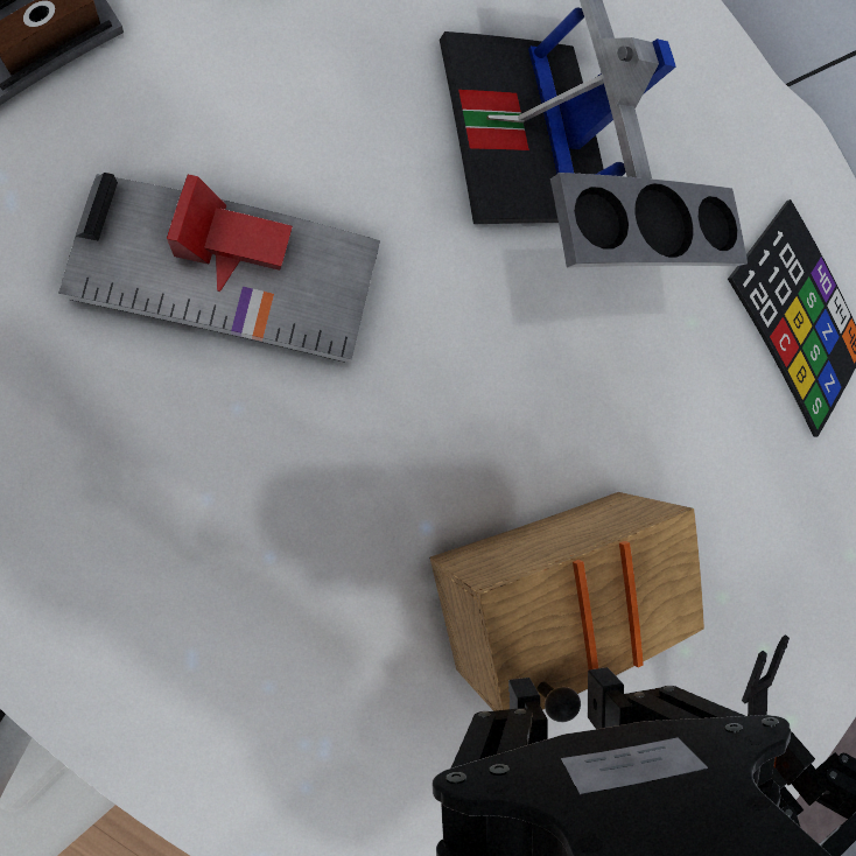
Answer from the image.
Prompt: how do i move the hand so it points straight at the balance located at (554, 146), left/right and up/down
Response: 1.5 cm to the right, then 22.3 cm up.

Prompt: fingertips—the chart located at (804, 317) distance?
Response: Roughly 27.6 cm.

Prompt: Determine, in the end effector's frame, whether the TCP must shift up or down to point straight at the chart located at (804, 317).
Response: Up.

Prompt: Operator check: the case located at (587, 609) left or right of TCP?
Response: Right.

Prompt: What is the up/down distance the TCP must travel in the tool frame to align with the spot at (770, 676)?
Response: 0.7 cm down.

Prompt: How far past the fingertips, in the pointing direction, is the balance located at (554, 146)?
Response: Roughly 4.8 cm.

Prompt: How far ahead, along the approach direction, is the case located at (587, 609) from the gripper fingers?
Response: Roughly 1.7 cm.

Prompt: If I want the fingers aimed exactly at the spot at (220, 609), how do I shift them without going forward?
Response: 12.6 cm to the left, then 2.1 cm up.

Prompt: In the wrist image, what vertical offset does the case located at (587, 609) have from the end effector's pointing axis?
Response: 2.7 cm up.

